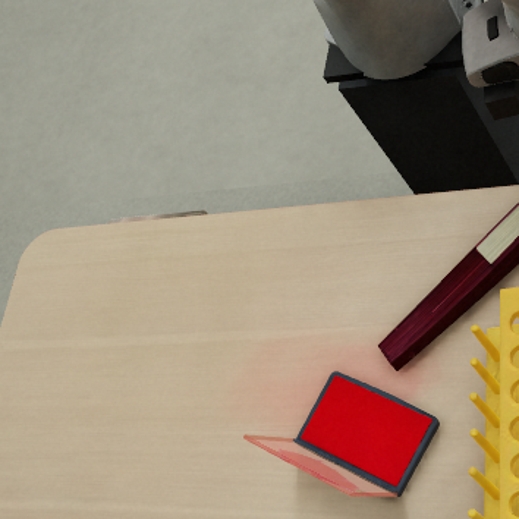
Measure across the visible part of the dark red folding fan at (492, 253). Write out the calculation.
Physical span ≈ 4.2 cm
Endpoints: (479, 240), (510, 272)
Apparent span = √((510 − 479)² + (272 − 240)²) = 45 px
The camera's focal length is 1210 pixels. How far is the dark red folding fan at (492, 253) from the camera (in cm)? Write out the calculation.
Depth = focal length × physical span / apparent span = 1210 × 4.2 / 45 = 112.9 cm
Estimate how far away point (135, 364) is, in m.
1.304
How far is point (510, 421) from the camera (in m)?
0.991
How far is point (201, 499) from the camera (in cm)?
118.8
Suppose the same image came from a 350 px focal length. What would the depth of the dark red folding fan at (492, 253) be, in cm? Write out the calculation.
Depth = focal length × physical span / apparent span = 350 × 4.2 / 45 = 32.7 cm
